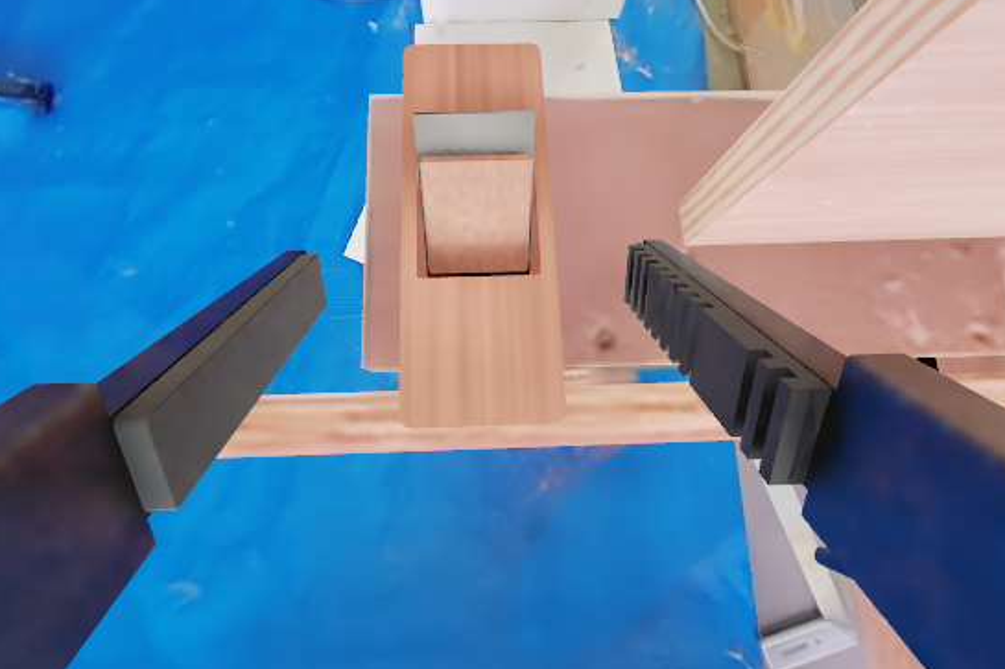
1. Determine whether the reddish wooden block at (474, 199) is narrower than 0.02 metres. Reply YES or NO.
NO
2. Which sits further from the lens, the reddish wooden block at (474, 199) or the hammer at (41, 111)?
the hammer
